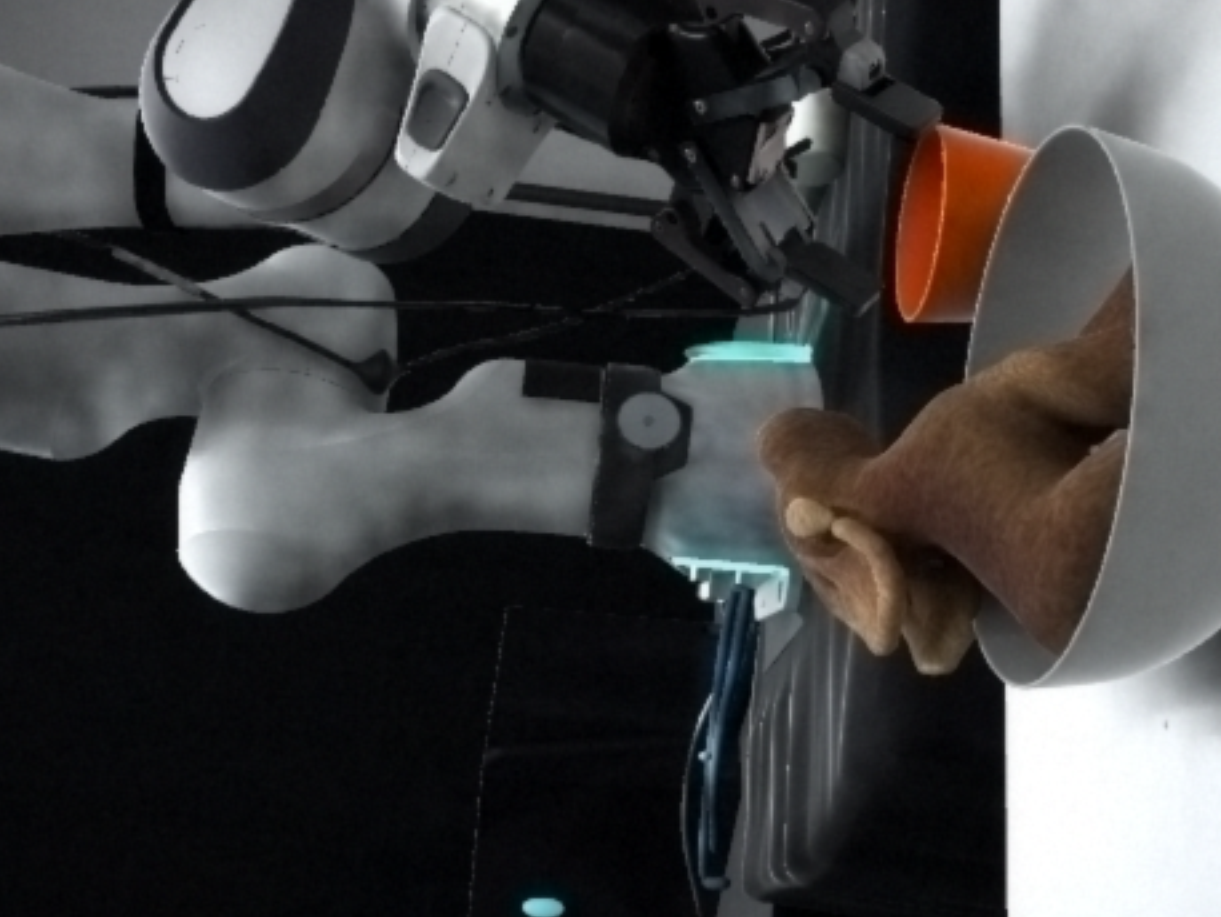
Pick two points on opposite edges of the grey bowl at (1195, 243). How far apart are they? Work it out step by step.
Actual size: about 14.5 cm
Opposite edges: (1133, 141), (1150, 668)
Size in pixels = sqrt((1150 - 1133)^2 + (668 - 141)^2) = 527 px
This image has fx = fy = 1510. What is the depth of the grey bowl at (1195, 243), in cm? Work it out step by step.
Depth = focal length * actual size / size in pixels = 1510 * 14.5 / 527 = 41.5 cm
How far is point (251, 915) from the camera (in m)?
2.090
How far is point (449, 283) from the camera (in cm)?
248.0
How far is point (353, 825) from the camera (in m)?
2.147
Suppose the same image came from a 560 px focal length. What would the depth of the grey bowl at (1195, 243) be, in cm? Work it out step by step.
Depth = focal length * actual size / size in pixels = 560 * 14.5 / 527 = 15.4 cm
